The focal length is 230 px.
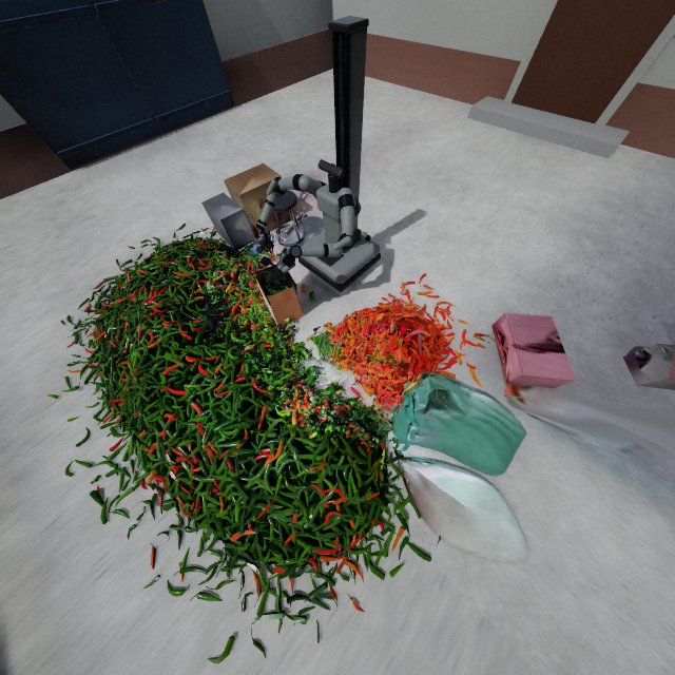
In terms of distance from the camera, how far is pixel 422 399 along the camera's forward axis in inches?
51.90

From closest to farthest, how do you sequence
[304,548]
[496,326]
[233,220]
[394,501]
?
[304,548]
[394,501]
[496,326]
[233,220]

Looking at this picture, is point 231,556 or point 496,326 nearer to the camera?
point 231,556

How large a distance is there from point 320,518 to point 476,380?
3.784 ft

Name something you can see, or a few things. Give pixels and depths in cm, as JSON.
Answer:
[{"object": "round stool", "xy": [286, 201], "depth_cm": 181.1}, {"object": "grey case", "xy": [238, 231], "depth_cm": 197.4}, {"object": "whitish pointed oval sheet", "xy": [436, 492], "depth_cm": 113.4}, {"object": "crumpled green slab", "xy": [448, 413], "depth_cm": 121.9}, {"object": "pink box", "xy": [536, 348], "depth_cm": 137.6}]

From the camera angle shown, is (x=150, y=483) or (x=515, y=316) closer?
(x=150, y=483)

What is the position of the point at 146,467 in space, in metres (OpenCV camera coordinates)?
(-1.030, 0.701, 1.255)

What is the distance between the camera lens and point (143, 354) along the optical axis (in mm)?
1314

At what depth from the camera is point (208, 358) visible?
4.504 ft

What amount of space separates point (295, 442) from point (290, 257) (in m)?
0.934

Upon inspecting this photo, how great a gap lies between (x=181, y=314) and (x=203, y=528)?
4.104 feet

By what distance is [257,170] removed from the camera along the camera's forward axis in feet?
6.417

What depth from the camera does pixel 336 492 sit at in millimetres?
1042

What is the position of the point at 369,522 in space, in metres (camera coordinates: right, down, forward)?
(0.150, 0.861, 1.085)

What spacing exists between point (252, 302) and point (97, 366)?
1.087 meters

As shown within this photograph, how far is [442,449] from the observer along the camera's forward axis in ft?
4.072

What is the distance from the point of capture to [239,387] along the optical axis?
124.0 cm

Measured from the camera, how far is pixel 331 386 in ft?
4.694
